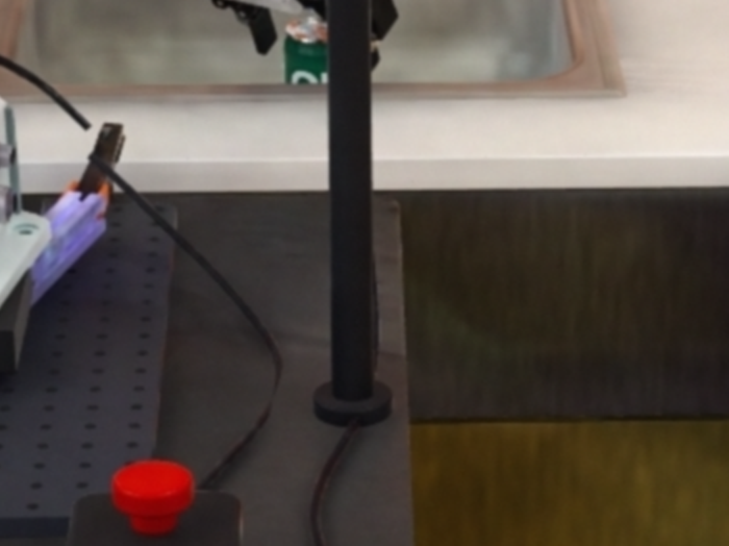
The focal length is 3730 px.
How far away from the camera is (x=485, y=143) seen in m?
2.604

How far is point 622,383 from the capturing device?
8.695 ft

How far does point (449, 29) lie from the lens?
301.5cm

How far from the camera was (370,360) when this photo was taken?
216.7 cm

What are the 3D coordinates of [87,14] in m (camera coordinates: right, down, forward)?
(-0.222, -0.208, 3.005)

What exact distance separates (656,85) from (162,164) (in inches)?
14.94

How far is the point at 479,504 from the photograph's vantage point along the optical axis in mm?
2684

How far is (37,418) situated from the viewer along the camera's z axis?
2.153 meters

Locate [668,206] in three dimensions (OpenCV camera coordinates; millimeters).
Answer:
(212, -46, 2597)

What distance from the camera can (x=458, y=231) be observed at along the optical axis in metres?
2.602

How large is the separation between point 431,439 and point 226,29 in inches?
19.57

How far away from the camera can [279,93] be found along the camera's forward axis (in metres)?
2.689

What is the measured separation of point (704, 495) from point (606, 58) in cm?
33.2

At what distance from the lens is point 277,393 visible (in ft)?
7.256

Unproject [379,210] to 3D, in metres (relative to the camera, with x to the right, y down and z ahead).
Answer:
(0.010, -0.041, 2.475)

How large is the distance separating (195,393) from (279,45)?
84.4 centimetres
